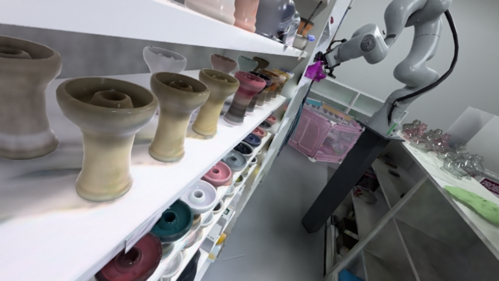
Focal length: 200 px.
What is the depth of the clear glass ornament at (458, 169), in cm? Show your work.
Actual size ~ 11.9 cm
Edge pixels: (456, 155), (461, 180)
Size in the image = sqrt((461 - 456)**2 + (180 - 155)**2) = 25 px
Distance from the camera = focal length * actual size / size in the image = 200 * 11.9 / 25 = 95.2 cm
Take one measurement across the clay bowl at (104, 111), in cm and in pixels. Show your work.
Actual size ~ 9.9 cm
Edge pixels: (102, 76), (126, 193)
Size in the image = sqrt((126 - 102)**2 + (193 - 76)**2) = 119 px
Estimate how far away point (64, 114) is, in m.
0.125
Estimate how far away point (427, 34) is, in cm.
101.1
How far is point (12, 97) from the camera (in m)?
0.152
